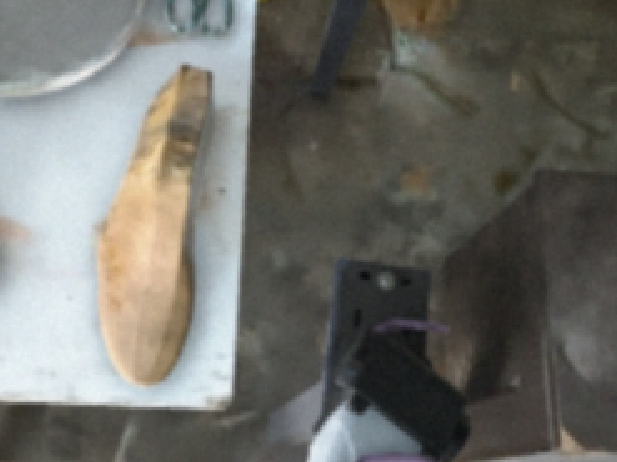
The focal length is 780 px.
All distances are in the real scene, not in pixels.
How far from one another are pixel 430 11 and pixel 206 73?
101.7 cm

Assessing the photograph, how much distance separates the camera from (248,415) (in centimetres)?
125.4

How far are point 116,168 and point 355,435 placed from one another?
1.077 ft

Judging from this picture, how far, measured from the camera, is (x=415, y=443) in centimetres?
45.9

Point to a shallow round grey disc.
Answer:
(51, 36)

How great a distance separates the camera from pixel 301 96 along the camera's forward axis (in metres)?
1.44

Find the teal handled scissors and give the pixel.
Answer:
[198, 16]

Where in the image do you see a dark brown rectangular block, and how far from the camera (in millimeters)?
(600,360), 939 millimeters

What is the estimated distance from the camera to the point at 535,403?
97.7 cm

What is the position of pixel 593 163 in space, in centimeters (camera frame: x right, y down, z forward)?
(54.9, -13.0, 148.5)

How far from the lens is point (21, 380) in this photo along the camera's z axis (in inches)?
23.54

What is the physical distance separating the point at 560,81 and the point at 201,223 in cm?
110.0

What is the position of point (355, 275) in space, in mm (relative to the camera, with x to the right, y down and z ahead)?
(39, 36, 633)

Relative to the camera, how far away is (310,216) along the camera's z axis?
4.491 feet

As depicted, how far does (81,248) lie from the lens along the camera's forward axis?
633mm

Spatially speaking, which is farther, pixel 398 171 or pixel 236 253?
pixel 398 171

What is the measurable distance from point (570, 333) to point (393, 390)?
1.784 ft

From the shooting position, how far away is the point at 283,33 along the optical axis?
1.47m
